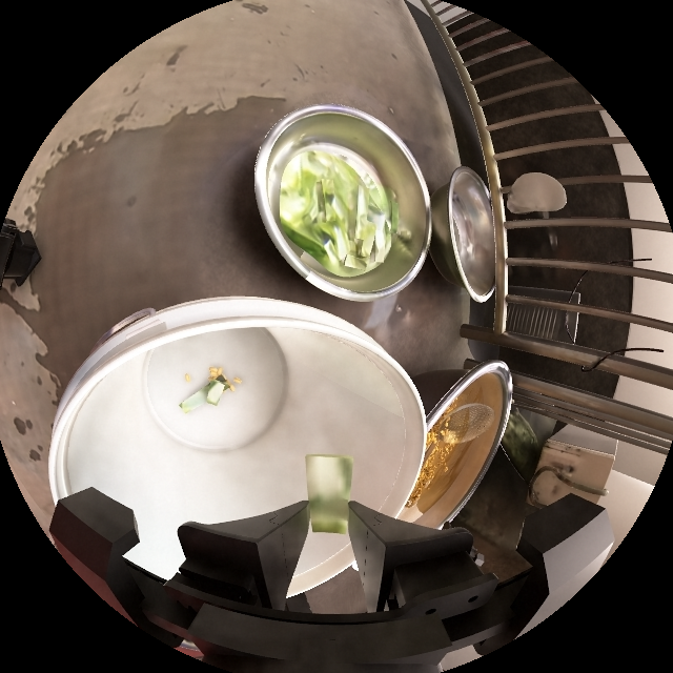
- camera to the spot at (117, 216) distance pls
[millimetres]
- 219 mm
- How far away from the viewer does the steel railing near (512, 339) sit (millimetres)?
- 562 mm
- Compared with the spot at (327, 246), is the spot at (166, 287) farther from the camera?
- Nope
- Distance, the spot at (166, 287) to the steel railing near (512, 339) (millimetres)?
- 800 mm
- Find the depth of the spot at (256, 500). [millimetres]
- 267 mm
